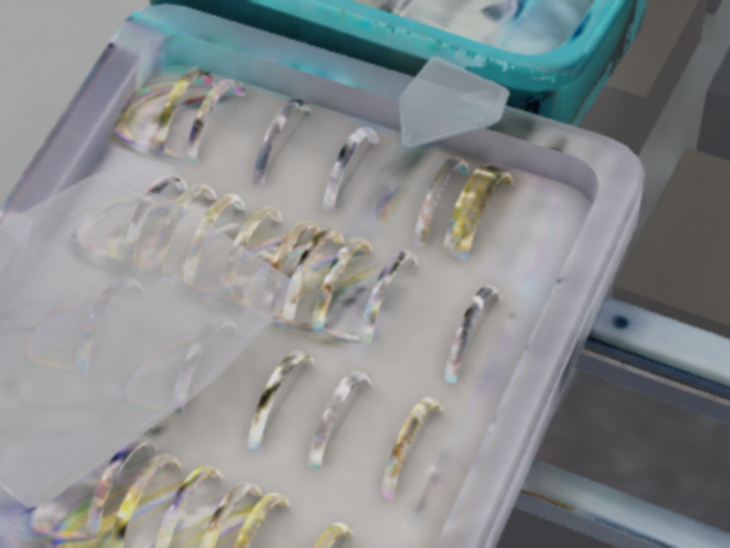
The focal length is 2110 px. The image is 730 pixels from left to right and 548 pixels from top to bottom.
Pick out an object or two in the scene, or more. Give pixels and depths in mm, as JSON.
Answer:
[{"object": "wide gold bangle", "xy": [466, 216], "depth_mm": 1163}, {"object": "silver bangle", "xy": [458, 350], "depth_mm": 1104}]

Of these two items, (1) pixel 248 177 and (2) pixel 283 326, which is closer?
(2) pixel 283 326

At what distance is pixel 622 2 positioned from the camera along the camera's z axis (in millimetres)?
1220

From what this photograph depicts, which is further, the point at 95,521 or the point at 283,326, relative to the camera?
the point at 283,326

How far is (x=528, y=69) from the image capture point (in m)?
1.178

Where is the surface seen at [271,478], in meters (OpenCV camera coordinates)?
(-0.047, 0.104, 1.069)

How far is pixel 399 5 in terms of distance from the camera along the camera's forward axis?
1.283 m

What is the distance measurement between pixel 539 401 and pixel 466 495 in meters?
0.069

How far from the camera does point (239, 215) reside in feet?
3.902

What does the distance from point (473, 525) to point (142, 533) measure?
16.5 centimetres

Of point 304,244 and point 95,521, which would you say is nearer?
point 95,521

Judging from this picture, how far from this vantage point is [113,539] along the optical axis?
3.383ft

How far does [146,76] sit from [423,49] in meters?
0.176

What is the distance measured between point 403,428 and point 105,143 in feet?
0.929

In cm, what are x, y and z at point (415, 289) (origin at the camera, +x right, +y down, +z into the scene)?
(2.8, 0.9, 115.3)

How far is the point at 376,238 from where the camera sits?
1.179m

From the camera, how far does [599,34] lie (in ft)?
3.940

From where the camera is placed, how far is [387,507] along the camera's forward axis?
105.8 cm
